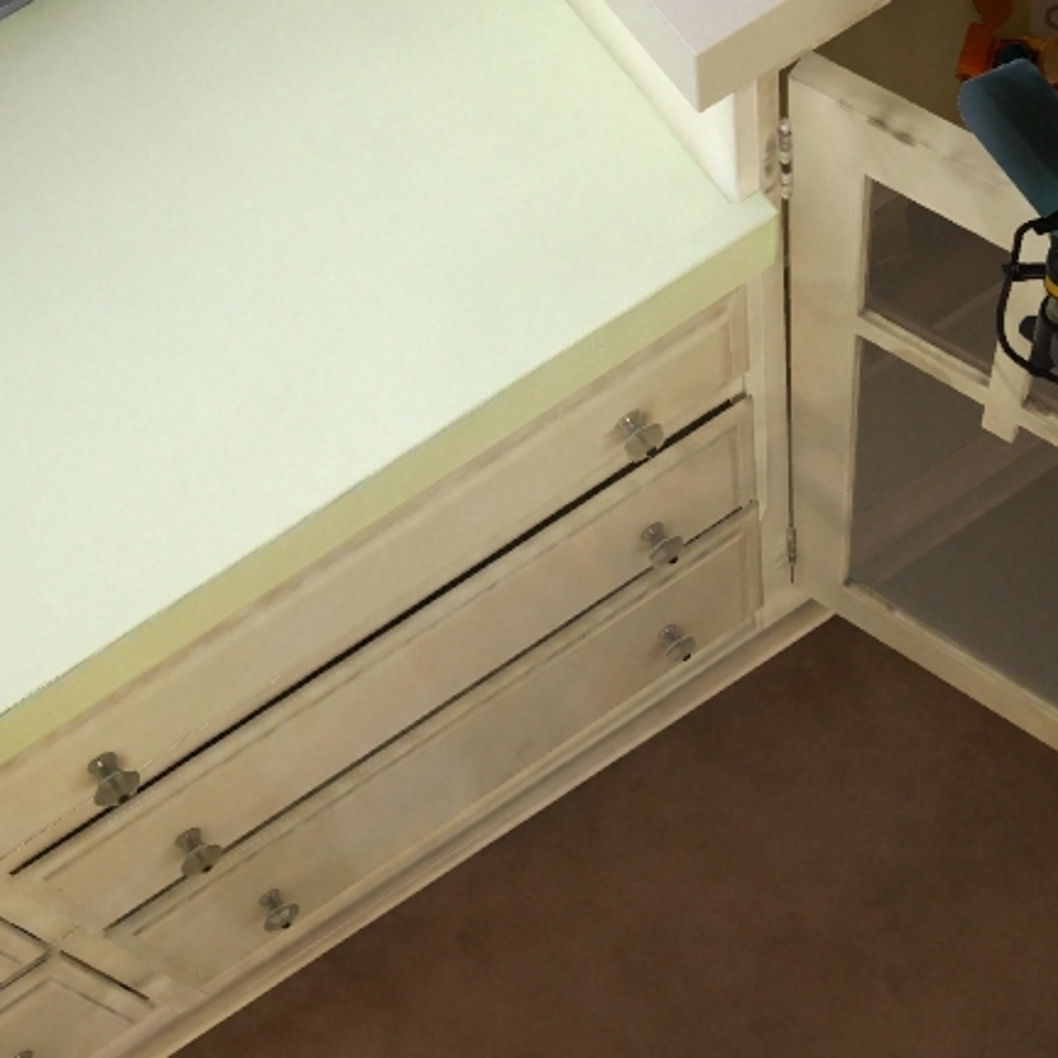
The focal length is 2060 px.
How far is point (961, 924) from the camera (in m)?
2.007
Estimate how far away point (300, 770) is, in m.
1.622
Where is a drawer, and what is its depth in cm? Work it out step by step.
Position in the image: (329, 709)
Opposite edges: (51, 909), (754, 446)
Apparent size = √((754 - 51)² + (909 - 446)²) = 842 px
Real size ≈ 64.7 cm
Depth = focal length · real size / apparent size = 2060 · 64.7 / 842 = 158.3 cm
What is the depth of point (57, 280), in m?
1.344
